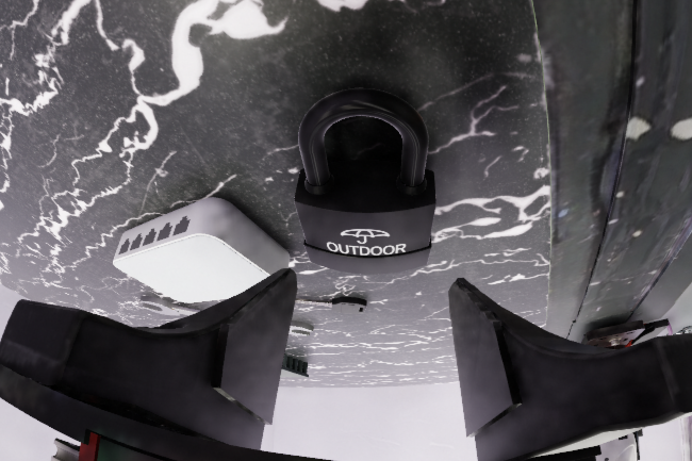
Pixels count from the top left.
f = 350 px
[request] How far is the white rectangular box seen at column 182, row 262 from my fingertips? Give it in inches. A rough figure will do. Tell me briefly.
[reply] Looks like 4 inches.
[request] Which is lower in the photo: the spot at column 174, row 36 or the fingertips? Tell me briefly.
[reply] In the photo, the fingertips appear lower than the spot at column 174, row 36.
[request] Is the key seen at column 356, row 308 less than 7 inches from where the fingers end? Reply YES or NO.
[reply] YES
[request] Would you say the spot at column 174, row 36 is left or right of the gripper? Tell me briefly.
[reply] That's left.
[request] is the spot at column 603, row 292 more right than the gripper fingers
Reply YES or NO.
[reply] YES
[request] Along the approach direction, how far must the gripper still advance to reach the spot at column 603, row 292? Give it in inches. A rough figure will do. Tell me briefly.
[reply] 2 inches more.
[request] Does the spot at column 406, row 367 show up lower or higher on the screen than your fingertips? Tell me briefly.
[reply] The spot at column 406, row 367 is lower in the photo.
